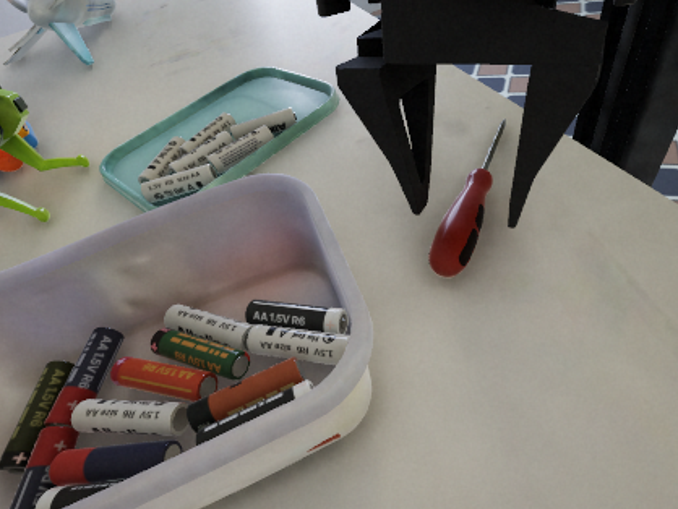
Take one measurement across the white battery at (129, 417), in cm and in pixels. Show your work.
True span ≈ 1.4 cm
Endpoints: (129, 434), (131, 400)
Span in pixels = √((131 - 129)² + (434 - 400)²) = 34 px
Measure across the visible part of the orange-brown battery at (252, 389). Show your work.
True span ≈ 5.0 cm
Endpoints: (188, 420), (301, 366)
Span in pixels = √((301 - 188)² + (420 - 366)²) = 125 px
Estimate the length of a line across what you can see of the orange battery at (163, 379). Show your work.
True span ≈ 1.4 cm
Endpoints: (160, 395), (167, 363)
Span in pixels = √((167 - 160)² + (395 - 363)²) = 33 px
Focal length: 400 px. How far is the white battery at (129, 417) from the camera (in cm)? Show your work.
Distance = focal length · true span / span in pixels = 400 · 1.4 / 34 = 16.5 cm
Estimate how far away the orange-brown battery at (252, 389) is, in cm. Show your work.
Distance = focal length · true span / span in pixels = 400 · 5.0 / 125 = 16.0 cm
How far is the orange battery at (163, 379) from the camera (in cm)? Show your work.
Distance = focal length · true span / span in pixels = 400 · 1.4 / 33 = 17.0 cm
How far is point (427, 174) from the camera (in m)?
0.204
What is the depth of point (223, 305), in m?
0.218
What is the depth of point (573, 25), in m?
0.115
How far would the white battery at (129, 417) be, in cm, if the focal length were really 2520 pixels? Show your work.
Distance = focal length · true span / span in pixels = 2520 · 1.4 / 34 = 103.8 cm
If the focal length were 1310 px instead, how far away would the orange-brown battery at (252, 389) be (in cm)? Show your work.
Distance = focal length · true span / span in pixels = 1310 · 5.0 / 125 = 52.4 cm
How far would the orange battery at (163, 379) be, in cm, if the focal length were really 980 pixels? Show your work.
Distance = focal length · true span / span in pixels = 980 · 1.4 / 33 = 41.6 cm
